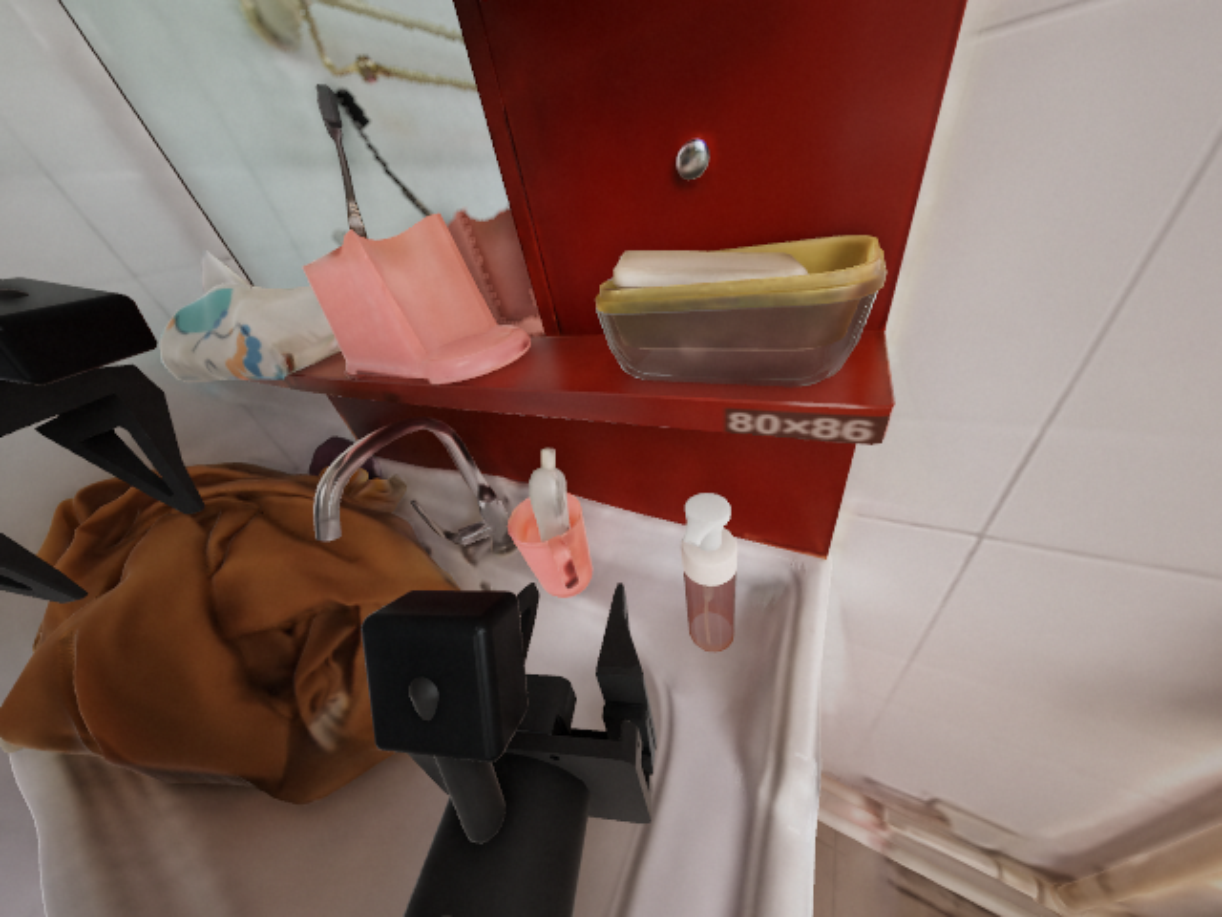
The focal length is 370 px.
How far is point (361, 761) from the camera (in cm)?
40.2
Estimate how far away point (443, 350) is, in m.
0.322
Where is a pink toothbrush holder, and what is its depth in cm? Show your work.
Pixel: (396, 293)
Opposite edges: (389, 238), (448, 383)
Apparent size = √((448 - 389)² + (383 - 238)²) = 157 px
Physical size ≈ 12.9 cm
Distance = focal length × physical size / apparent size = 370 × 12.9 / 157 = 30.4 cm
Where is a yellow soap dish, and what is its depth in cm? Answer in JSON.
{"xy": [856, 260], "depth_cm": 19.5}
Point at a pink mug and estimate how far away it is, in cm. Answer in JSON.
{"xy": [568, 556], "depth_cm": 35.0}
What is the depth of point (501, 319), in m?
0.356
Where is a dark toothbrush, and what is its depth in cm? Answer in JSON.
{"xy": [335, 123], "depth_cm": 29.7}
